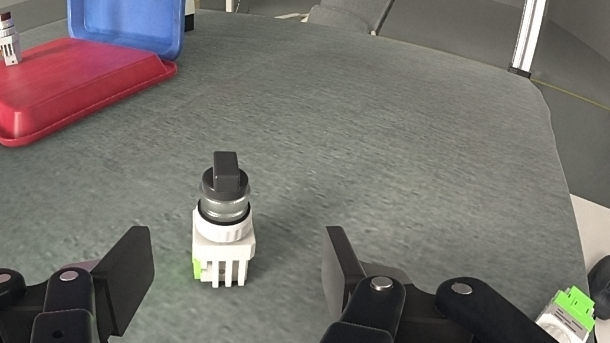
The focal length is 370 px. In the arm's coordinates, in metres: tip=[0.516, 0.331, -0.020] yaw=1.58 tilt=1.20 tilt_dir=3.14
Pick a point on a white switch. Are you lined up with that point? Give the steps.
White switch: at (232, 237)
Where the gripper would land if lowered straight down: (240, 335)
Gap right in the image: about -0.005 m
Gap up in the image: about 0.031 m
Image right, in the arm's axes = (cos(yaw), sin(yaw)) = (cos(1.58), sin(1.58)) = (-0.009, 1.000)
Image up, in the arm's axes = (-sin(yaw), cos(yaw)) = (-1.000, -0.009)
Move = gap right * image right + gap up * image up = -0.005 * (-0.009, 1.000) + 0.031 * (-1.000, -0.009) = (-0.031, -0.005) m
Goal = tip + move = (0.516, 0.331) + (-0.031, -0.005) = (0.485, 0.326) m
Distance to move = sqrt((-0.031)^2 + (-0.005)^2) = 0.031 m
Lined up (within 0.02 m)? 0.031 >= 0.02, so no
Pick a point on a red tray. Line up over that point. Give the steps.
Red tray: at (73, 81)
Where the gripper would land if lowered straight down: (240, 335)
Gap right in the image: about -0.211 m
Gap up in the image: about 0.265 m
Image right, in the arm's axes = (cos(yaw), sin(yaw)) = (cos(1.58), sin(1.58)) = (-0.009, 1.000)
Image up, in the arm's axes = (-sin(yaw), cos(yaw)) = (-1.000, -0.009)
Move = gap right * image right + gap up * image up = -0.211 * (-0.009, 1.000) + 0.265 * (-1.000, -0.009) = (-0.263, -0.213) m
Goal = tip + move = (0.516, 0.331) + (-0.263, -0.213) = (0.253, 0.118) m
Distance to move = sqrt((-0.263)^2 + (-0.213)^2) = 0.338 m
Lined up already (within 0.02 m)? 0.338 >= 0.02, so no
